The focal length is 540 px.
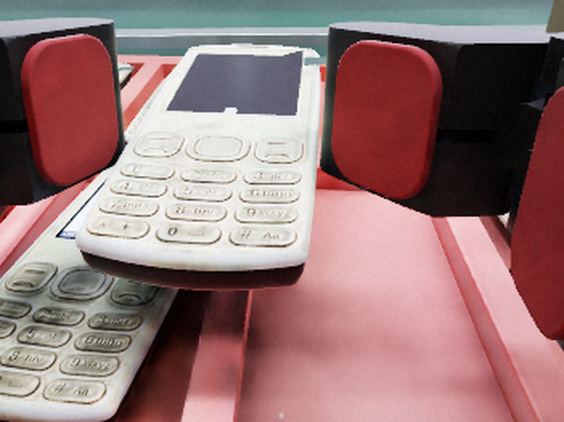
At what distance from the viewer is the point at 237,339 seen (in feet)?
0.47

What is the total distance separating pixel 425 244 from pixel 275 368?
0.279 feet

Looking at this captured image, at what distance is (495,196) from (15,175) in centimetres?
10.9

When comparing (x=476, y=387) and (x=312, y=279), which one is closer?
(x=476, y=387)

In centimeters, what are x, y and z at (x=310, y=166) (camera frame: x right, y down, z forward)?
(0.7, -1.2, 14.3)

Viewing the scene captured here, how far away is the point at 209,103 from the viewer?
17.3 centimetres

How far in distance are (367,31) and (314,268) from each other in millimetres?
88

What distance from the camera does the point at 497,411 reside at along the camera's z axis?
0.461 feet

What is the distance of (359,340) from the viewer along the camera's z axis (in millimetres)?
161

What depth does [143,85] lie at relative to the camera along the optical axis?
33.3 cm

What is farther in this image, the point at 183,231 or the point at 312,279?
the point at 312,279

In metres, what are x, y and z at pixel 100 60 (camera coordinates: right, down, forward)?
(-0.046, -0.038, 0.135)

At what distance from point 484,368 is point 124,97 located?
245 mm

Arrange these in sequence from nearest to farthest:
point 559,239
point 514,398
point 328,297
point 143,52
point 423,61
1. point 559,239
2. point 423,61
3. point 514,398
4. point 328,297
5. point 143,52

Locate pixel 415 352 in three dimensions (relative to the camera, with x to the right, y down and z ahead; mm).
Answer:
(38, 41, 158)

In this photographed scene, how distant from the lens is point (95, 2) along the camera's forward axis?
739mm

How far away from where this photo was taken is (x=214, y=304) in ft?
0.51

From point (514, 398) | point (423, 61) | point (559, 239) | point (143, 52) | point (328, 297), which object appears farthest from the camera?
point (143, 52)

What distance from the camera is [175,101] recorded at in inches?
6.83

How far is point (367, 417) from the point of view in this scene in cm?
13.7

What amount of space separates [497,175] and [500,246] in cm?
9.3

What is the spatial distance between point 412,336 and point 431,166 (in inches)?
2.50

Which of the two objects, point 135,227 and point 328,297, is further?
point 328,297
